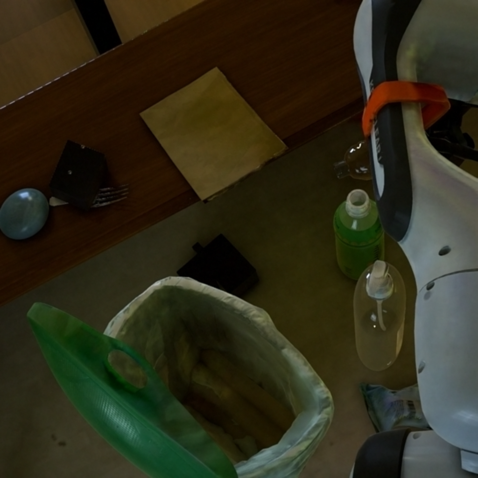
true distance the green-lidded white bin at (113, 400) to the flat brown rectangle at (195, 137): 49.4 centimetres
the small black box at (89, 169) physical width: 6.5 centimetres
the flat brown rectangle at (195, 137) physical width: 13.5 centimetres
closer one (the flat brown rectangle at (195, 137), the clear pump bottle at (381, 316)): the clear pump bottle
